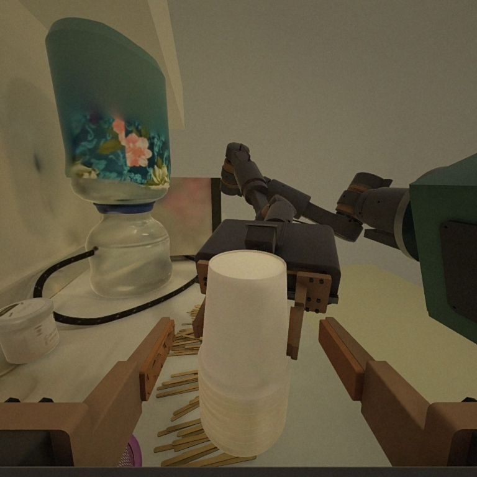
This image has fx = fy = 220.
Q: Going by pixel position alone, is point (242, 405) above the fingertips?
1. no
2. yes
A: 1
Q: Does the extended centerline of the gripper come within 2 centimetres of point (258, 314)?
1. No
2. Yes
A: 2
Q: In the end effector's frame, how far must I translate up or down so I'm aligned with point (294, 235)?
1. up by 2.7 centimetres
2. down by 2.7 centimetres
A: 1
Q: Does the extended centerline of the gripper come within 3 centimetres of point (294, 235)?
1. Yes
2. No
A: 2
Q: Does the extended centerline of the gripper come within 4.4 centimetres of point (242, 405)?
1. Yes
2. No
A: 2
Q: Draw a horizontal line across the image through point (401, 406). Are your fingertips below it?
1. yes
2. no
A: 2
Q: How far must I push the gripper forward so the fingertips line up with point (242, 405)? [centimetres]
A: 1.1 centimetres
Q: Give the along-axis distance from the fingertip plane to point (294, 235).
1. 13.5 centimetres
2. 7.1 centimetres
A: 1
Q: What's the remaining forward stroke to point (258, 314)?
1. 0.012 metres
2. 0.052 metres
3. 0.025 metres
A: 1
